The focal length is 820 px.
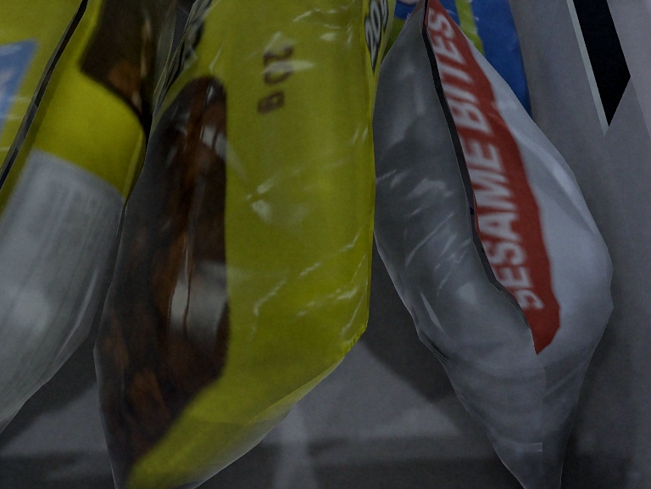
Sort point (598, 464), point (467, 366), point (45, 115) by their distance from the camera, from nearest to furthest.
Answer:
point (45, 115) < point (467, 366) < point (598, 464)

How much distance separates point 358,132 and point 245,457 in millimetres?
100

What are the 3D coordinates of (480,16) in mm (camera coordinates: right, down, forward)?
(39, -57, 205)

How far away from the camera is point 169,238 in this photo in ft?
0.43

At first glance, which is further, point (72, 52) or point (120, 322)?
point (120, 322)

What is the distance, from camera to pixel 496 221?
0.13 metres

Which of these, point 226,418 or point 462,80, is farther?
point 462,80

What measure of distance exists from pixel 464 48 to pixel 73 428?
0.410 feet

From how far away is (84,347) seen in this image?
0.21m

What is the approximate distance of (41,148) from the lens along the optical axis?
110mm

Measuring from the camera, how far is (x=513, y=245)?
132 mm

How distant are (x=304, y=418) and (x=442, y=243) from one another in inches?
2.86

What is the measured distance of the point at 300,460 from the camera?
0.611 feet

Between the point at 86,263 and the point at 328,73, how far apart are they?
1.80 inches

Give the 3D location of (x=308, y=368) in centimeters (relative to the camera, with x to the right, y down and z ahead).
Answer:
(-0.2, 1.5, 10.3)

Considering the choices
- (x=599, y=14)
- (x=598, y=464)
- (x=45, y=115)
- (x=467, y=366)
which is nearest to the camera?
(x=45, y=115)

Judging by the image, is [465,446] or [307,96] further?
[465,446]

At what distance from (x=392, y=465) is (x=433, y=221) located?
68 mm

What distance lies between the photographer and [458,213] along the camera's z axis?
0.14 metres

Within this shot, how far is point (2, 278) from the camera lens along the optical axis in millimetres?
102

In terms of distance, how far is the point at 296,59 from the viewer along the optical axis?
0.13 m

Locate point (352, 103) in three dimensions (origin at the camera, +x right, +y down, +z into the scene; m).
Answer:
(0.004, -0.020, 0.120)

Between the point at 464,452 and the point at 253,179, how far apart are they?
0.307 feet
